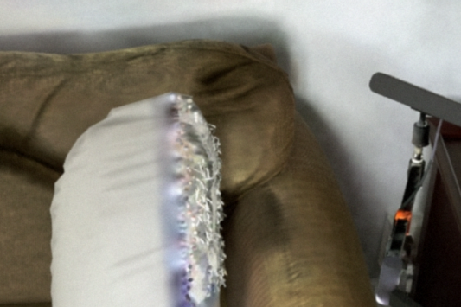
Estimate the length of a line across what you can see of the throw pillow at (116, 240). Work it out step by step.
True size ≈ 28.9 cm
Endpoints: (51, 242), (222, 239)
Size in pixels = √((222 - 51)² + (242 - 239)²) = 171 px
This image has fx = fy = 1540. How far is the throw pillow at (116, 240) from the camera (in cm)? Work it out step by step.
Distance from the camera = focal length · true size / size in pixels = 1540 · 28.9 / 171 = 260.3 cm
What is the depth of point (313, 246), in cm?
250.3
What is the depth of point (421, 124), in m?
2.15
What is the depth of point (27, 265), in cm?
261.8
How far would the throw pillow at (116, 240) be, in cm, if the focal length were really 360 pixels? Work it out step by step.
Distance from the camera = focal length · true size / size in pixels = 360 · 28.9 / 171 = 60.8 cm
